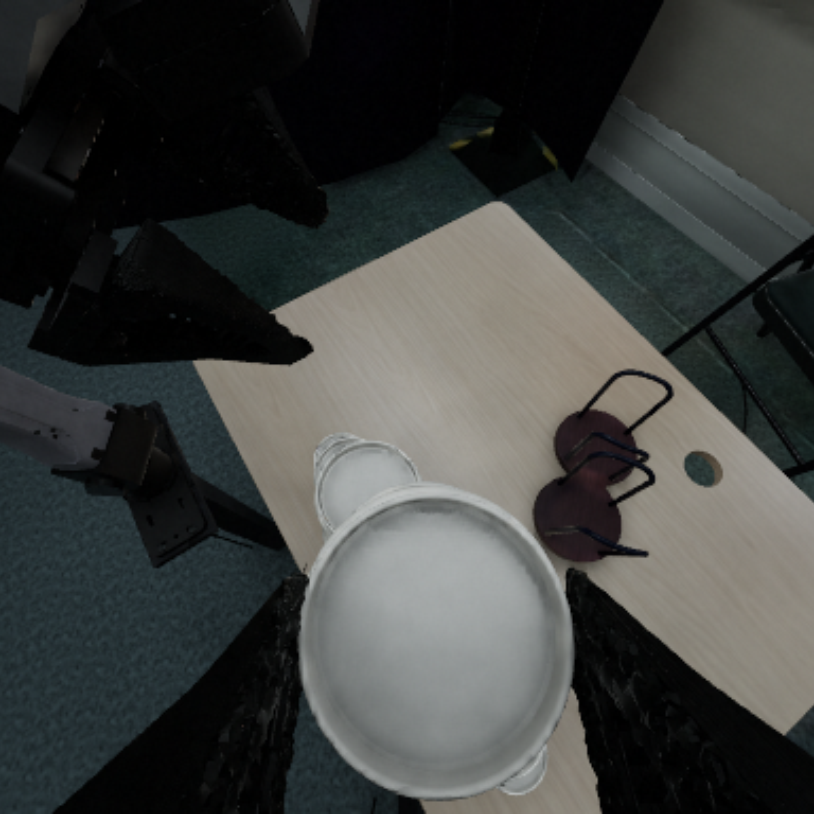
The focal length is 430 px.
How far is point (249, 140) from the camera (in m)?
0.187
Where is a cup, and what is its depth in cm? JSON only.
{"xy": [397, 598], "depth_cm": 10.0}
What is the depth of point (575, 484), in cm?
56.2
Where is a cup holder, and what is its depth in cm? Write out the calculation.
Position in the image: (596, 465)
Edge pixels: (585, 563), (615, 373)
Span in the image = √((615 - 585)² + (563 - 373)²) = 192 px
Physical span ≈ 23.1 cm
Distance from the camera = focal length · physical span / span in the image = 430 · 23.1 / 192 = 51.7 cm
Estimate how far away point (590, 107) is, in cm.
140.3
